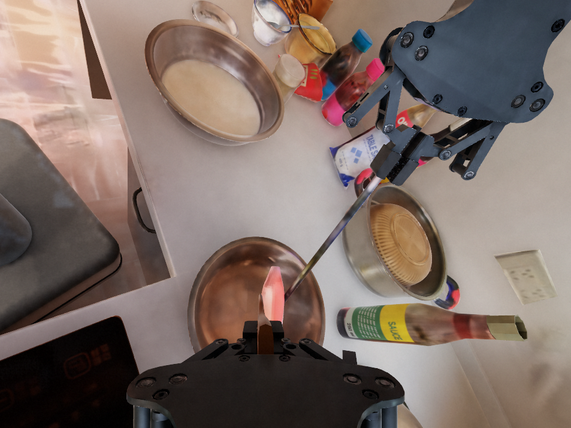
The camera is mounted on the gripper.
distance from camera to the brown spatula located at (266, 340)?
(a) 10 cm
(b) 7 cm
(c) 4 cm
(d) 3 cm
Answer: (a)
Could you tell me how far apart the long thin utensil located at (304, 272) and the brown spatula located at (266, 340) really are?
(a) 15 cm
(b) 32 cm
Answer: (a)
The long thin utensil located at (304, 272) — depth?
(a) 25 cm
(b) 46 cm
(c) 85 cm
Answer: (a)
Camera-to-point (381, 94) range?
(a) 15 cm
(b) 9 cm
(c) 26 cm
(d) 46 cm
Answer: (a)
Is it the case that point (410, 216) is closer to the camera than point (465, 102)?
(a) Yes
(b) No
Answer: (b)
Distance from point (456, 91) to point (410, 216)?
(a) 46 cm
(b) 22 cm
Answer: (a)
